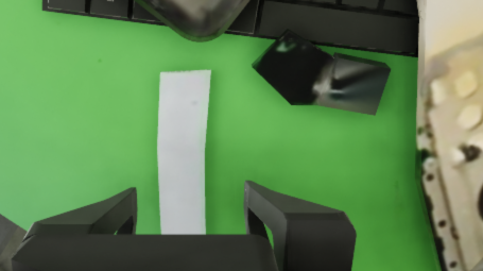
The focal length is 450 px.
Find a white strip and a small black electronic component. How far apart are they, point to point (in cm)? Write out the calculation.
White strip: pixel (183, 95), depth: about 20.2 cm
Small black electronic component: pixel (310, 72), depth: about 19.6 cm
Offset in the image plane: about 5.6 cm
Depth offset = 20.2 - 19.6 = 0.6 cm
Total distance = sqrt(offset in the image plane^2 + depth offset^2) = sqrt(5.6^2 + 0.6^2) = 5.6 cm
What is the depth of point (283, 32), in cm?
19.0
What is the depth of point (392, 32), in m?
0.191
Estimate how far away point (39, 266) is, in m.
0.118
